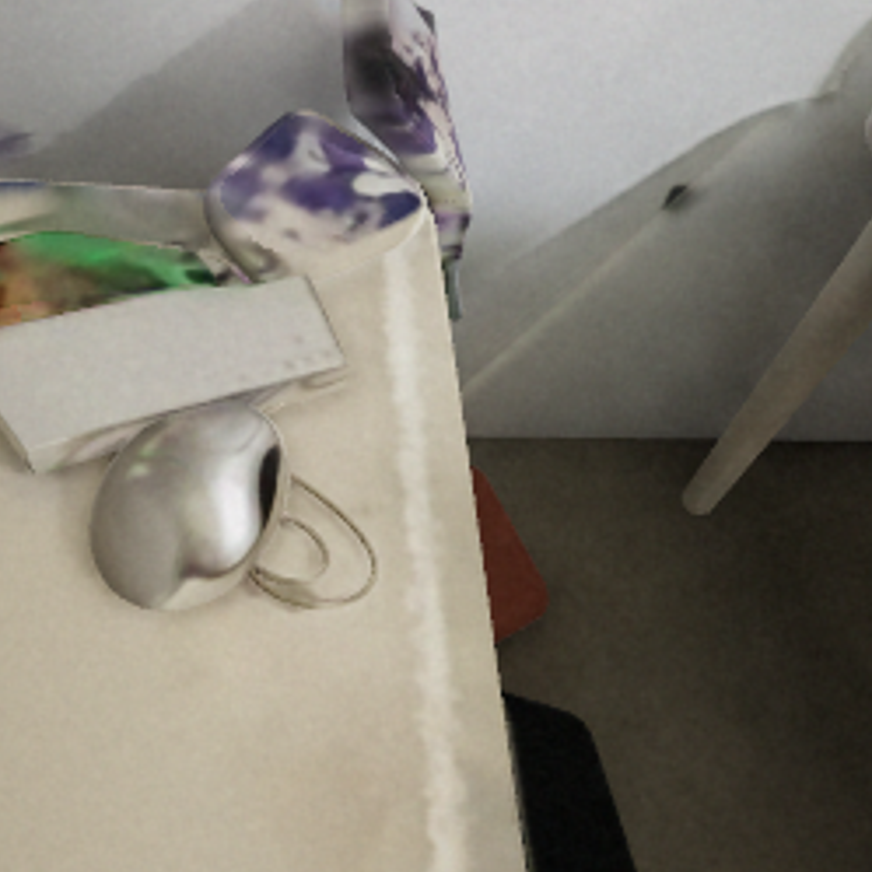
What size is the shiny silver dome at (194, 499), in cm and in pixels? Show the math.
Real size ≈ 14.4 cm
Edge pixels: (108, 586), (272, 422)
Apparent size = sqrt((272 - 108)^2 + (586 - 422)^2) = 232 px
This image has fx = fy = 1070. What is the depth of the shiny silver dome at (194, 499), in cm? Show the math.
Depth = focal length * real size / apparent size = 1070 * 14.4 / 232 = 66.4 cm
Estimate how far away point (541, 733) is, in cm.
119.6
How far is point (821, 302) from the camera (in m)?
1.162
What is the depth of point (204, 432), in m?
0.667
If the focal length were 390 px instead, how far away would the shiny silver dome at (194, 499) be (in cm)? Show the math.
Depth = focal length * real size / apparent size = 390 * 14.4 / 232 = 24.2 cm
